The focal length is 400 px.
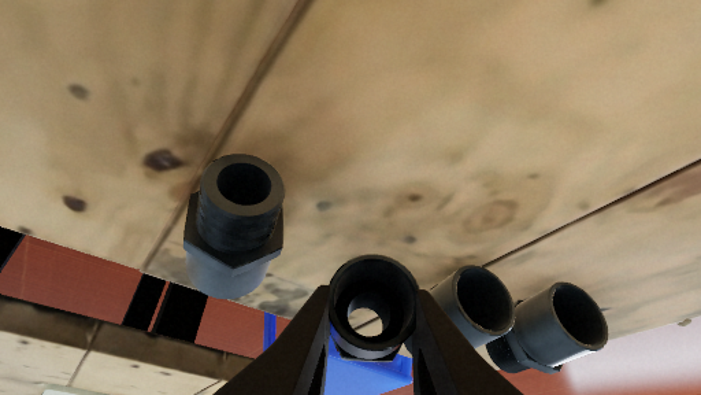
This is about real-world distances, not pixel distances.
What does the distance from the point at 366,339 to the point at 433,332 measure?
0.138ft

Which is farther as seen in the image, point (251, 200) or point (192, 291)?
point (192, 291)

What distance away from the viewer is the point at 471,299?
0.515ft

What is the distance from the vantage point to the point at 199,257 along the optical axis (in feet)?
0.349

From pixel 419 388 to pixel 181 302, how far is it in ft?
2.092

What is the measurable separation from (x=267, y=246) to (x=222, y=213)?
0.069ft

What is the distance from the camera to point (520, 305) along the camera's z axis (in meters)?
0.160

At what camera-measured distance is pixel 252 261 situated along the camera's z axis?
0.351 ft

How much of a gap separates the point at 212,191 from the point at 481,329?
0.306ft

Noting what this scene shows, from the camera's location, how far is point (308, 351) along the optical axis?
0.245 ft

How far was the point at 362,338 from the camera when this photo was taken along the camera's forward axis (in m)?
0.121

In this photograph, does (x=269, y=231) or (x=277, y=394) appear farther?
(x=269, y=231)

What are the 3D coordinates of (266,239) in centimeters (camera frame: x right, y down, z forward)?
(-2.3, 1.1, 10.9)

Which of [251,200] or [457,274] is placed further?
[457,274]

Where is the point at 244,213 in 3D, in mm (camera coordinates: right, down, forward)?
(-25, 4, 95)

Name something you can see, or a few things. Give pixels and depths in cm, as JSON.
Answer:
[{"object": "gray adapter", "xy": [386, 298], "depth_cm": 12.6}]

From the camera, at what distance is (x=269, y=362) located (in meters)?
0.070

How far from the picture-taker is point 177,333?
24.57 inches
